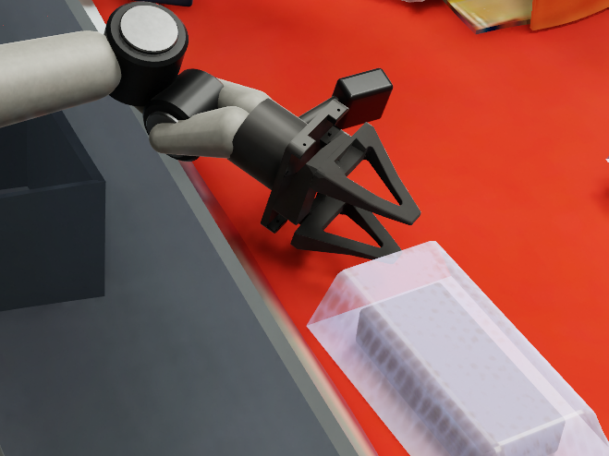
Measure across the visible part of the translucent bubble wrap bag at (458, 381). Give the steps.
True size ≈ 11.7 cm
Edge pixels: (397, 439), (516, 328)
Size in the image = √((516 − 397)² + (439 − 328)²) = 163 px
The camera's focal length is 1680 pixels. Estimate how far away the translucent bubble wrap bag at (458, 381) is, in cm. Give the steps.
Depth = focal length × true size / size in the image = 1680 × 11.7 / 163 = 120.6 cm
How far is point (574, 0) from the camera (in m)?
1.58
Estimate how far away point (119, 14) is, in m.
1.28
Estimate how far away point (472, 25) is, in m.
1.56
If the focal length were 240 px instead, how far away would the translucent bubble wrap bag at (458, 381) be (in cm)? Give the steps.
Depth = focal length × true size / size in the image = 240 × 11.7 / 163 = 17.2 cm
